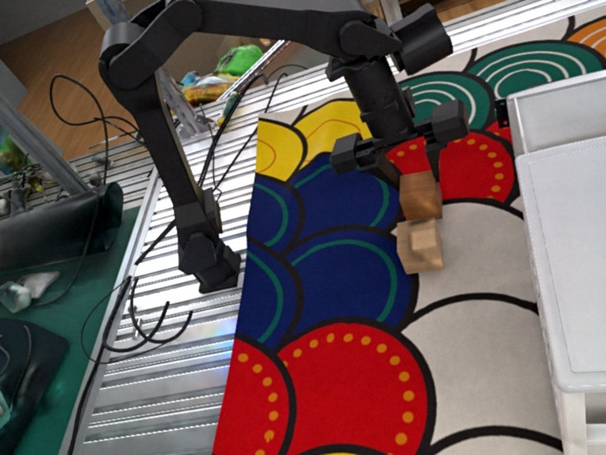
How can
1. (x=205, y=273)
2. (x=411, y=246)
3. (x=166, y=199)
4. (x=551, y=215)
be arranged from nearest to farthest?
(x=551, y=215), (x=411, y=246), (x=205, y=273), (x=166, y=199)

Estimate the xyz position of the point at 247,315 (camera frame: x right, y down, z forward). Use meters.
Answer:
(-0.079, 0.124, 0.759)

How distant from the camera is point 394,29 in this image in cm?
63.5

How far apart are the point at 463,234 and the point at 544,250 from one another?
29.1cm

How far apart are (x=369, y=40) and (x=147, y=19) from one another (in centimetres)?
25.4

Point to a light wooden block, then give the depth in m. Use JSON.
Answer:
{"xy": [412, 246], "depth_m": 0.682}

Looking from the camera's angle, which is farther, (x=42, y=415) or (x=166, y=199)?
(x=166, y=199)

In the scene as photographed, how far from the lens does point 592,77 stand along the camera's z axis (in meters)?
0.559

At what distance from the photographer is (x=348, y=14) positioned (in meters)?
0.586

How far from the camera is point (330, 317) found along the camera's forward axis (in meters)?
0.722

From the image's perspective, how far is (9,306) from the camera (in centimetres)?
108.1

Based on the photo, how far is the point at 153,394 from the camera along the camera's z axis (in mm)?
753

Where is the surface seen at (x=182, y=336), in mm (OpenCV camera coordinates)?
(-180, 163, 805)

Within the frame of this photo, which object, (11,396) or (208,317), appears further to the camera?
(11,396)

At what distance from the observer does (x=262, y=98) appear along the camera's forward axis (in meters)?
1.181

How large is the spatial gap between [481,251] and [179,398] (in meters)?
0.454

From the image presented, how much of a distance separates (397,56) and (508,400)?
408 millimetres

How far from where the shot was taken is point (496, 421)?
1.821 ft
